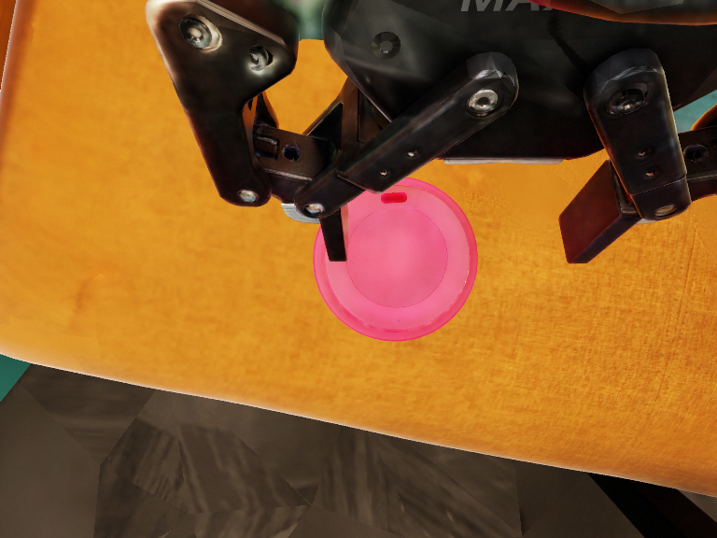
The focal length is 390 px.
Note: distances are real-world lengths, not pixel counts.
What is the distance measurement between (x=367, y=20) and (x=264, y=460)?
0.964 m

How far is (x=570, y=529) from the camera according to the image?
0.862 m

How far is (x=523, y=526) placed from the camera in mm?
866

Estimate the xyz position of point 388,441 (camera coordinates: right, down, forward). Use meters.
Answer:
(0.067, 0.379, 0.864)

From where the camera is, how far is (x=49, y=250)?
39.4cm

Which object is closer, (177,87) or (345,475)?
(177,87)

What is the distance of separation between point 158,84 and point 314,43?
160mm

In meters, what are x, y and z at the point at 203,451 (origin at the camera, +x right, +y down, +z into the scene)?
(-0.348, 0.411, 0.884)

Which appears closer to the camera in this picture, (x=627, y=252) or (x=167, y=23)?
(x=167, y=23)

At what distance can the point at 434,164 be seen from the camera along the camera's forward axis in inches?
15.15

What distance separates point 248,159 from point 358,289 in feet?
0.413

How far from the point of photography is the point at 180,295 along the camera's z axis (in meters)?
0.400

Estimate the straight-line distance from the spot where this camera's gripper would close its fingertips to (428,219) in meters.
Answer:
0.045

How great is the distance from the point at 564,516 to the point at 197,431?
2.728ft

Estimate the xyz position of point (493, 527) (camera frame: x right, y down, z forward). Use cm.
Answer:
(29.9, 57.1, 86.9)

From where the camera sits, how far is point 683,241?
0.379 meters

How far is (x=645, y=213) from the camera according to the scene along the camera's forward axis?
0.111 metres

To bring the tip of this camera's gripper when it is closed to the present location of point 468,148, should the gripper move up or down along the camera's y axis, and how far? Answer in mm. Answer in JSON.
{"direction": "up", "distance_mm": 22}

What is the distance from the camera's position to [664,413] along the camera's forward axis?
1.300 feet

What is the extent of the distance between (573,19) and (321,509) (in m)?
1.011

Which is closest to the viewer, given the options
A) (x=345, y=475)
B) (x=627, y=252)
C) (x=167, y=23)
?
(x=167, y=23)

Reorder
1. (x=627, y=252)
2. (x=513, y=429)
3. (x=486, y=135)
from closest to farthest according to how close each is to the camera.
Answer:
(x=486, y=135)
(x=627, y=252)
(x=513, y=429)

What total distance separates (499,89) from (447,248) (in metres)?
0.142

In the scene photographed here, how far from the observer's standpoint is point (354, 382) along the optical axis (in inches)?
16.26

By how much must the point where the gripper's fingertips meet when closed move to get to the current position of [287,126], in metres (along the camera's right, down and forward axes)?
(-0.109, -0.134, 0.218)

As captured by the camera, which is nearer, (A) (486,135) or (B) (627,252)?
(A) (486,135)

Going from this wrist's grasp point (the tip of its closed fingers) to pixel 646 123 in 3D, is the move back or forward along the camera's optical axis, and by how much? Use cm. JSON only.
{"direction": "back", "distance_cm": 9.5}
